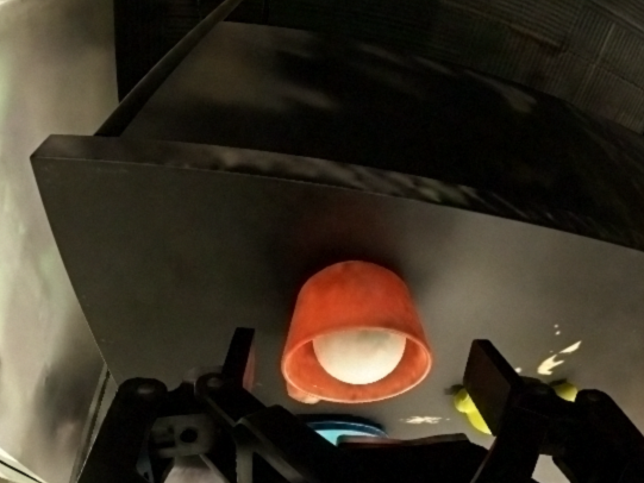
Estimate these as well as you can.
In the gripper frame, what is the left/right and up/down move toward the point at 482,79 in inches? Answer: right by 5 in, up by 6 in
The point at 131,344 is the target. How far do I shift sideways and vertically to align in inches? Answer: left by 5 in, down by 1 in
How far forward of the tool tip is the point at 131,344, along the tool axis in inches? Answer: 2 in
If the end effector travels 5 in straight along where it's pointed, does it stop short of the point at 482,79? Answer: yes
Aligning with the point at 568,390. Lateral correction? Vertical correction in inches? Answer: right by 6 in, down by 3 in
